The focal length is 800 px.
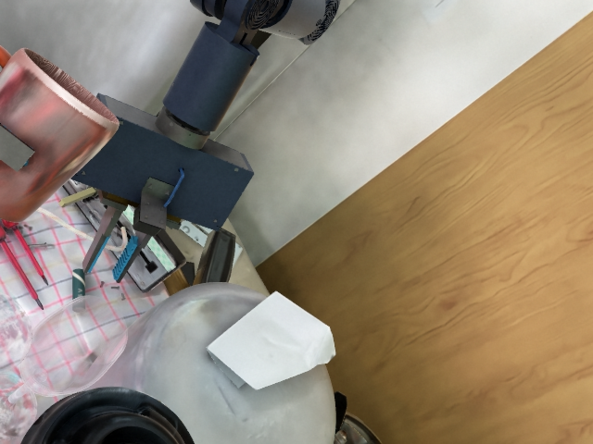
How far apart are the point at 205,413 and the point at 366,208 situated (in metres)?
0.695

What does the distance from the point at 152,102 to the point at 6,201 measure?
3.212 feet

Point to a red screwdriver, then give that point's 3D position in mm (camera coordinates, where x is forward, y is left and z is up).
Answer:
[14, 263], at (833, 294, -43)

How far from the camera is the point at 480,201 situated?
1197 mm

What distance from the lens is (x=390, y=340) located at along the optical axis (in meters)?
1.378

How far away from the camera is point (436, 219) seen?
49.40 inches

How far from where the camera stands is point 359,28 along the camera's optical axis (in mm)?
1266

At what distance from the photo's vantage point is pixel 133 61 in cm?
147.1

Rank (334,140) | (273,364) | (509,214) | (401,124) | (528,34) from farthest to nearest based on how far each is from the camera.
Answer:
(334,140) > (401,124) > (509,214) > (528,34) > (273,364)

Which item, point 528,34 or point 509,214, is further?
point 509,214

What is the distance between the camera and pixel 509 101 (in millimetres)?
1128

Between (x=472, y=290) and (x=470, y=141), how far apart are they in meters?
0.236

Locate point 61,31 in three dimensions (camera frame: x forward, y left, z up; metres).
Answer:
(1.592, 0.468, 0.379)

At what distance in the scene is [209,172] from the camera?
2.514 ft

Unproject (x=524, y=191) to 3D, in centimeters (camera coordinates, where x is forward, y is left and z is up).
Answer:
(114.7, -32.8, 4.3)

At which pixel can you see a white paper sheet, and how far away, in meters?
[262,361], 0.738 meters

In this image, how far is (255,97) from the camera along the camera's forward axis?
1.437 m

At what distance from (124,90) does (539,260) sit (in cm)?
82.1

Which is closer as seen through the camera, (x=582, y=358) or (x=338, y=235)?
(x=582, y=358)
